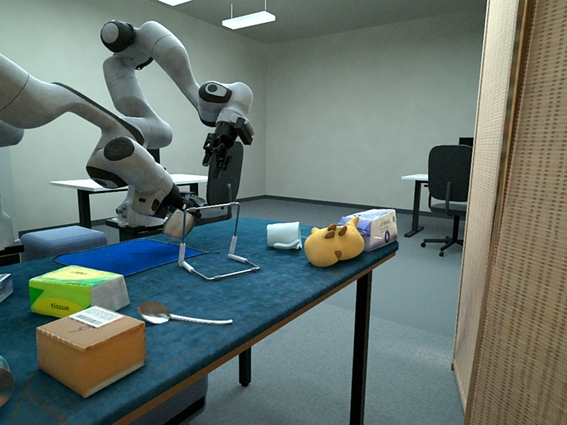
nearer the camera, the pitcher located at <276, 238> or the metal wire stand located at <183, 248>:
The metal wire stand
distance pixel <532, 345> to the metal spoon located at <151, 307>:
112cm
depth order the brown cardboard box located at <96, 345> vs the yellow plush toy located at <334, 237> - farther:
The yellow plush toy
